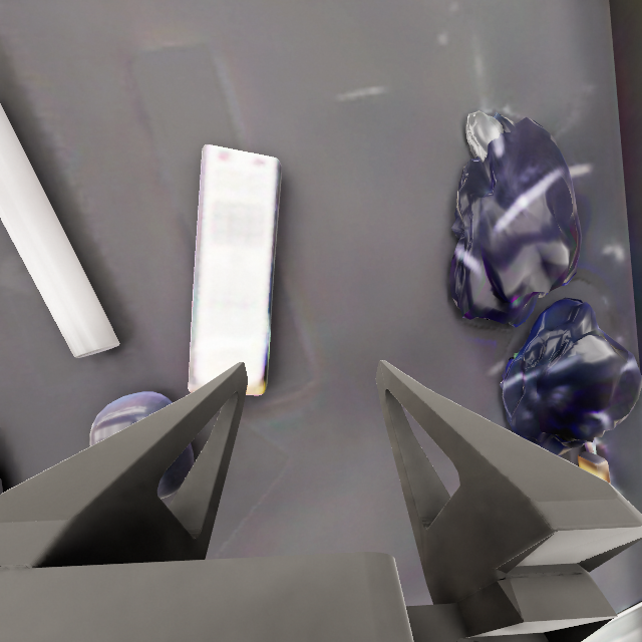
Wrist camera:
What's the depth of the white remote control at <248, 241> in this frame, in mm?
About 146mm.

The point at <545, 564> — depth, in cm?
About 4.3cm.

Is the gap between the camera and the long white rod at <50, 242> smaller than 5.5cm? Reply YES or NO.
NO.

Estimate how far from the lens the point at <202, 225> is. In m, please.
About 0.141m.

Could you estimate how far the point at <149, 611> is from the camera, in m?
About 0.026m.

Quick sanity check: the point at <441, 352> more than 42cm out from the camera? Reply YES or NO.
NO.

